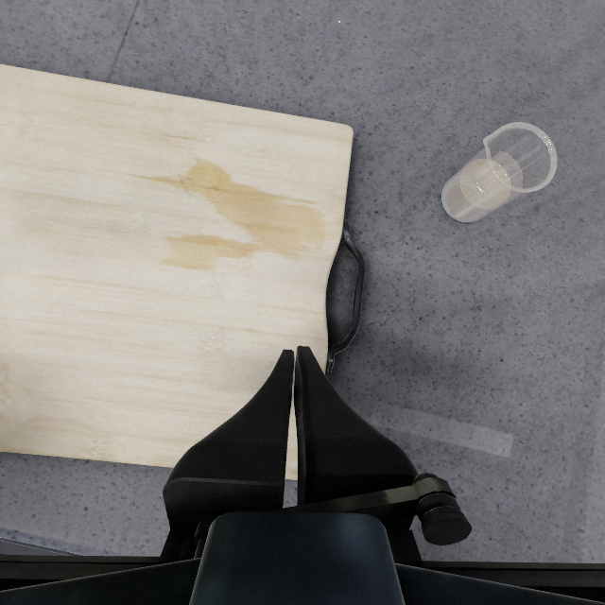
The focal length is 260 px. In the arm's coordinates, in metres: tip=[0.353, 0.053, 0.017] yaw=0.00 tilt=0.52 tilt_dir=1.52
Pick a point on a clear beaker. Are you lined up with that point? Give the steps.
Clear beaker: at (529, 157)
Where the gripper would land: (292, 350)
Gap right in the image ≈ 0.164 m
Gap up in the image ≈ 0.143 m
Image right, in the arm's axes = (cos(yaw), sin(yaw)) = (cos(0.00), sin(0.00)) = (1.000, 0.000)
Image up, in the arm's axes = (-sin(yaw), cos(yaw)) = (0.000, 1.000)
Move = gap right × image right + gap up × image up = 0.164 × (1.000, 0.000) + 0.143 × (0.000, 1.000) = (0.164, 0.143) m
Target = tip + move = (0.353, 0.053) + (0.164, 0.143) = (0.517, 0.196) m
Length of the move = √(0.164² + 0.143²) = 0.218 m
Lined up (within 0.02 m)? 0.218 ≥ 0.02, so no
